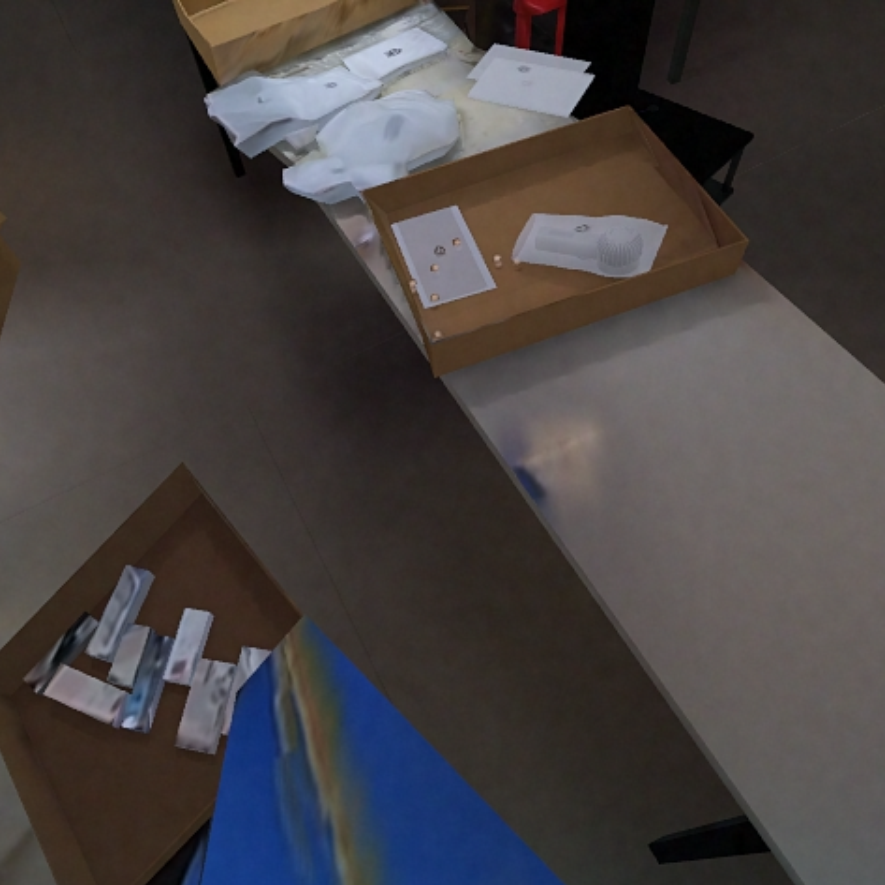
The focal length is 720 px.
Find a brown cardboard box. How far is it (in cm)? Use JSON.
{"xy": [586, 152], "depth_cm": 115.2}
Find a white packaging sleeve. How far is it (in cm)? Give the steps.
Pixel: (420, 251)
Edge pixels: (410, 269), (475, 243)
Size in the image = √((475 − 410)² + (269 − 243)²) = 70 px
Real size ≈ 10.6 cm
Depth = focal length × real size ÷ size in the image = 720 × 10.6 ÷ 70 = 109.0 cm
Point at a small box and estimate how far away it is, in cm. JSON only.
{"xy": [154, 689], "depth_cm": 122.2}
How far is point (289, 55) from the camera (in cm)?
143.7
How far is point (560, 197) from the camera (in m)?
1.112
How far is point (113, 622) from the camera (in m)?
1.292
